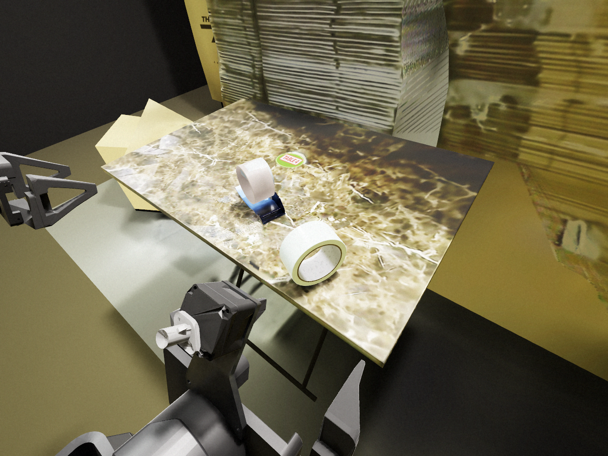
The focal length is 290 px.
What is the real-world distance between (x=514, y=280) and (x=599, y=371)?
1.415 ft

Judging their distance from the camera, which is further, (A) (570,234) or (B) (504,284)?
(B) (504,284)

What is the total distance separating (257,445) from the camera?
0.490 feet

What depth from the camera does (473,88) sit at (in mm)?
760

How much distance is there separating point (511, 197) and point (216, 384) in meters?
0.987

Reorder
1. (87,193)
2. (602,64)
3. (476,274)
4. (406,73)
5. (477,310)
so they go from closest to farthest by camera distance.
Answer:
(87,193) → (602,64) → (406,73) → (476,274) → (477,310)

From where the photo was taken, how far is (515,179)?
0.822 metres

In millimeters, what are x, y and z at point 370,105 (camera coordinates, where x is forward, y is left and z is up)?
(890, -207, 381)

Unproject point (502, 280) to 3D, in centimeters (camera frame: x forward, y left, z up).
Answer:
(104.1, -72.1, -19.0)

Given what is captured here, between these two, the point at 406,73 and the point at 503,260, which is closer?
the point at 406,73

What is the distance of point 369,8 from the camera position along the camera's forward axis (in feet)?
2.408

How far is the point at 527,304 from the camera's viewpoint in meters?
1.035

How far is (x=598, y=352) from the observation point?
37.99 inches

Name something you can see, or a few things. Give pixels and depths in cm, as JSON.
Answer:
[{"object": "tape roll", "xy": [335, 255], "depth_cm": 48.0}]

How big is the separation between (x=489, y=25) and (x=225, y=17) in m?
0.851

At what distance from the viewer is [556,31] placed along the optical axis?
0.607 m

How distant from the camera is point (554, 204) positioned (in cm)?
79.5

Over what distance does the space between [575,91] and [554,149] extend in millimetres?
137
